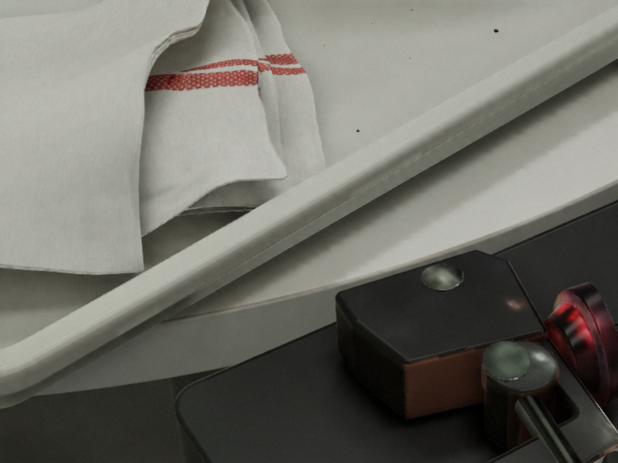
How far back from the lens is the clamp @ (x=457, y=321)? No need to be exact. ~41 cm
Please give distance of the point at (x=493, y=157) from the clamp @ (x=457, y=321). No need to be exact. ~22 cm
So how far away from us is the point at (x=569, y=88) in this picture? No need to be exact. ~65 cm
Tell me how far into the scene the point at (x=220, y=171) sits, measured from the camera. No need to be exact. ~57 cm
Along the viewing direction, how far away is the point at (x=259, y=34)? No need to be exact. ~67 cm
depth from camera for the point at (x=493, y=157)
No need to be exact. ~62 cm
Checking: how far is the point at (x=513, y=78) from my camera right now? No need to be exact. ~60 cm
